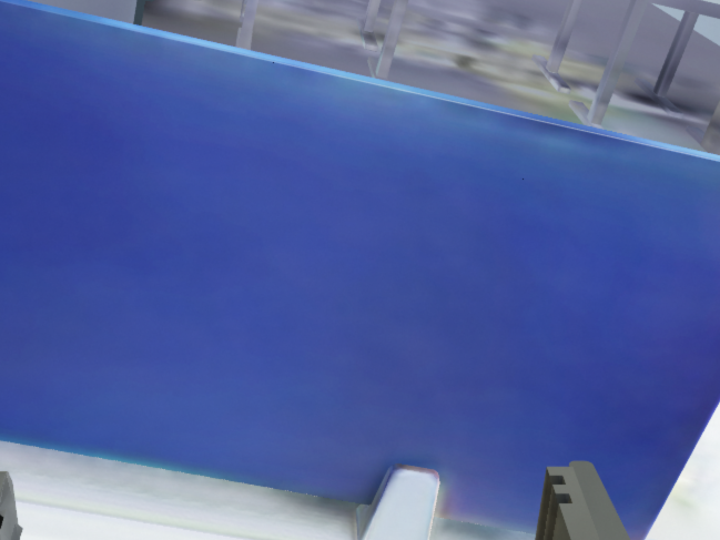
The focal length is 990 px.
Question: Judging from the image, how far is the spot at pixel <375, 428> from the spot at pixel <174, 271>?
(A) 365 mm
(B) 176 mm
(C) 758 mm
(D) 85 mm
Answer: (B) 176 mm

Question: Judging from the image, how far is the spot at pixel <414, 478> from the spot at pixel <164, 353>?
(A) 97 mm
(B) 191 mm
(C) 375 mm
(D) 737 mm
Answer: (B) 191 mm

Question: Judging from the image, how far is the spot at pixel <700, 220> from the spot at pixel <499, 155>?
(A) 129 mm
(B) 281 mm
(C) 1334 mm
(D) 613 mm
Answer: (A) 129 mm

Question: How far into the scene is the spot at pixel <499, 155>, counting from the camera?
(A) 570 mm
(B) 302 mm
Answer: (A) 570 mm

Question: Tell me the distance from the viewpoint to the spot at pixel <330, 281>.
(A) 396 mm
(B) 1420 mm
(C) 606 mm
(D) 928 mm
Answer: (C) 606 mm

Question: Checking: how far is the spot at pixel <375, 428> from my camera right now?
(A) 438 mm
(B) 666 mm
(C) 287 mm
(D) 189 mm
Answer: (B) 666 mm

